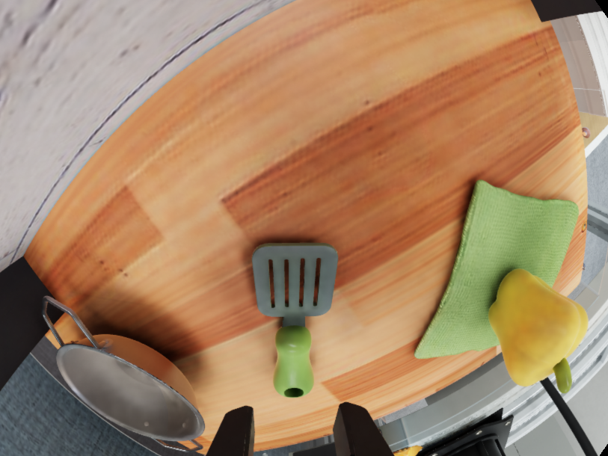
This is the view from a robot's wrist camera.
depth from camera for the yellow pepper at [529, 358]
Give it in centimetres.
7.9 cm.
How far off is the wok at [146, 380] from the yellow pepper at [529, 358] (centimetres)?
22.3 cm.
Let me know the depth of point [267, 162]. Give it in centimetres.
9.5 cm.
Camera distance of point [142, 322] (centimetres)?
12.1 cm.
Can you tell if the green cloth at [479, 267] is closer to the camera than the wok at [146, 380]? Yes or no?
Yes.
